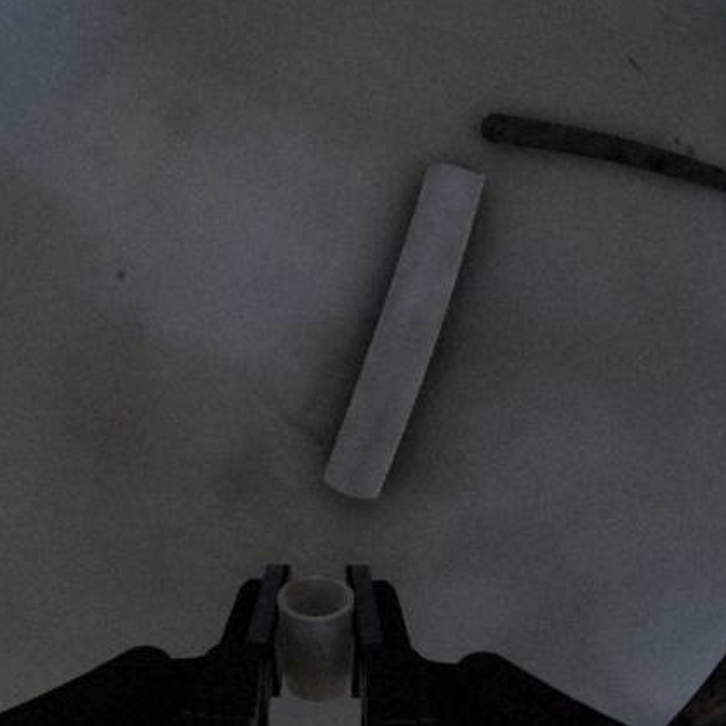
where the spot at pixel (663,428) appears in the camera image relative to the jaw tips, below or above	above
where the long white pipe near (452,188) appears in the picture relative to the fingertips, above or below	above
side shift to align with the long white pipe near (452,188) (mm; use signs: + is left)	-41
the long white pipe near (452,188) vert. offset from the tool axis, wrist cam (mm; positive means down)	-123
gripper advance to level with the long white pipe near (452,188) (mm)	19
